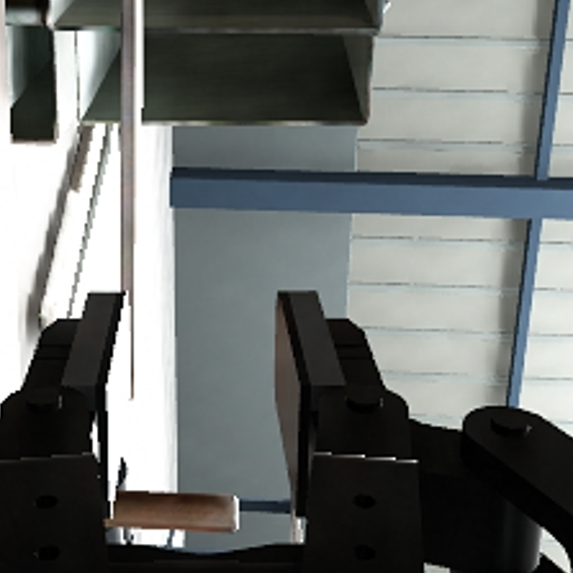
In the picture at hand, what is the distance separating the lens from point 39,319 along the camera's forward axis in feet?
1.321

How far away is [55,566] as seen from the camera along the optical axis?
110 mm

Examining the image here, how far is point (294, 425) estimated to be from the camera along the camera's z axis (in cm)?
16.7

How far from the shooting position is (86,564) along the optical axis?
4.36 inches

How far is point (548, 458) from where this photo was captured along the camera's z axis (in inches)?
5.58

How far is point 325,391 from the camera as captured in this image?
0.523 feet

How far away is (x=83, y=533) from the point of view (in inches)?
4.53

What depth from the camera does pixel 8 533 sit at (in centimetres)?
11.5

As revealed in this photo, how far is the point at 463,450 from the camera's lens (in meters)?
0.148
